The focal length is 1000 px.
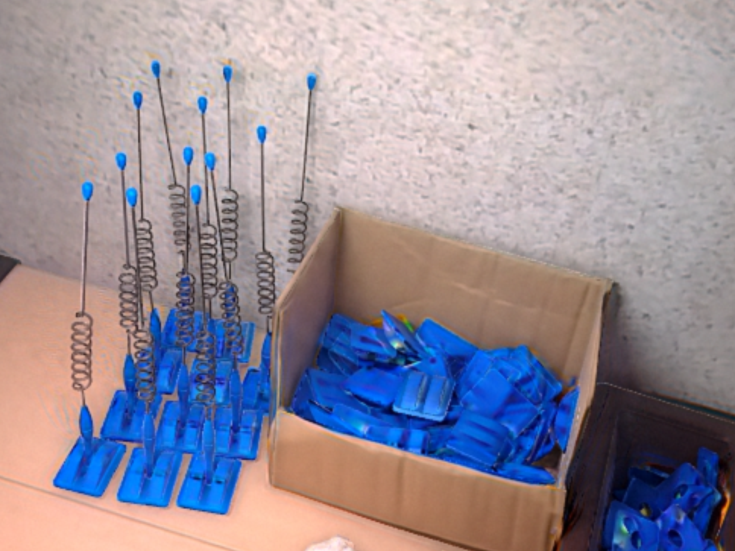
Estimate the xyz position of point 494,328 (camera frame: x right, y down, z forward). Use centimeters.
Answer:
(9.0, 3.8, 71.1)

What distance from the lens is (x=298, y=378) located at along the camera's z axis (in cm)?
67.8

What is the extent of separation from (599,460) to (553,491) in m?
0.07

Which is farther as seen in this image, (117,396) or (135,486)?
(117,396)

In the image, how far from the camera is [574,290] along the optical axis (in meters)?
0.67

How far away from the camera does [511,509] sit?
0.61 m

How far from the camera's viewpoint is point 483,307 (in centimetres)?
70.3

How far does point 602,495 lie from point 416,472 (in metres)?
0.12

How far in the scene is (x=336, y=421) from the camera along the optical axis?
632 mm

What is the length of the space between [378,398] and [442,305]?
0.284 feet

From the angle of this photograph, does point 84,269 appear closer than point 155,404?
Yes

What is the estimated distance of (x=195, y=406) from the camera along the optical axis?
70.2 centimetres

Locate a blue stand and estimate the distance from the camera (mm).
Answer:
(152, 484), 646 mm

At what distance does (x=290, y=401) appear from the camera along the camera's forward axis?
66.9 cm

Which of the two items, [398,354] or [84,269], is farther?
[398,354]

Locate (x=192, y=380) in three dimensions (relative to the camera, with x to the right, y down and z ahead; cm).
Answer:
(-12.7, 7.6, 72.7)

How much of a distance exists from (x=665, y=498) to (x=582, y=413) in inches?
4.83

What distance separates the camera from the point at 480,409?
66.7 cm
